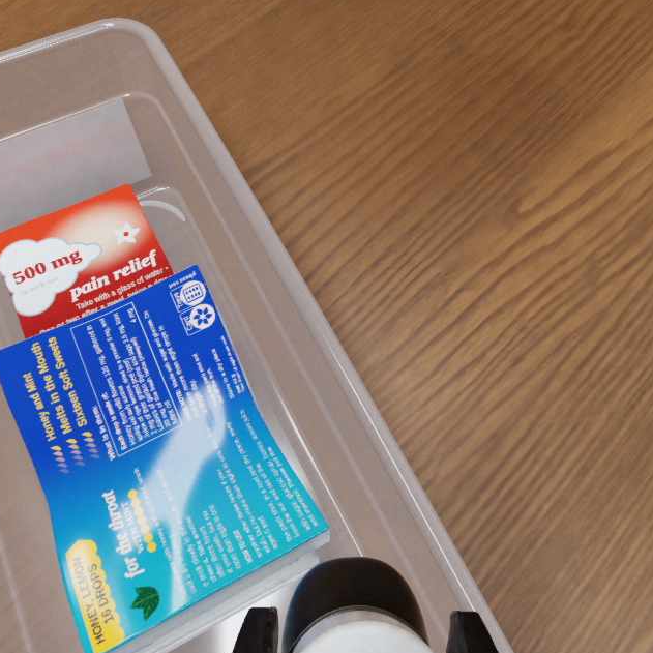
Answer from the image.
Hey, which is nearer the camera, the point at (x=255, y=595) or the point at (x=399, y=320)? the point at (x=255, y=595)
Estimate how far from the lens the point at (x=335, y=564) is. 14.1 cm
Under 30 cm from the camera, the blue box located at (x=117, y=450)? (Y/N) Y
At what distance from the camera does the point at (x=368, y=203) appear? 34.1 cm
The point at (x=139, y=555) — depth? 20.1 cm
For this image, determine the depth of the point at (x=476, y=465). 28.5 cm
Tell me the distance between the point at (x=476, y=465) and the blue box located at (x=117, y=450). 15.5 cm
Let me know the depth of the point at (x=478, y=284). 32.2 cm
